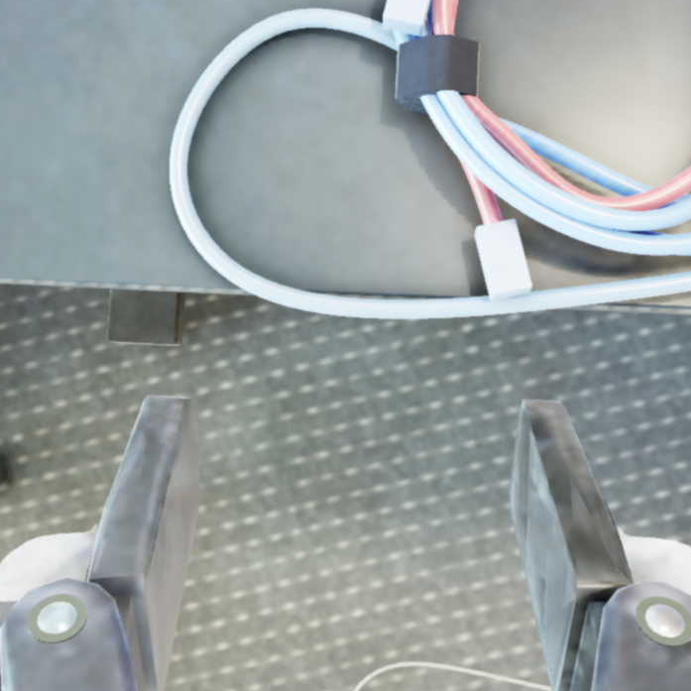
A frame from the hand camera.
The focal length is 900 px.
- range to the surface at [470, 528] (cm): 93
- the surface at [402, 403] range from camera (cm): 94
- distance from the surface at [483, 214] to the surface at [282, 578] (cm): 74
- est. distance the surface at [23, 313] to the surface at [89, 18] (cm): 74
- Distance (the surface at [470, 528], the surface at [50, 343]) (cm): 48
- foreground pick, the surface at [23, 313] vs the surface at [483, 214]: surface at [483, 214]
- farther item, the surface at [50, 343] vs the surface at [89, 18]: surface at [50, 343]
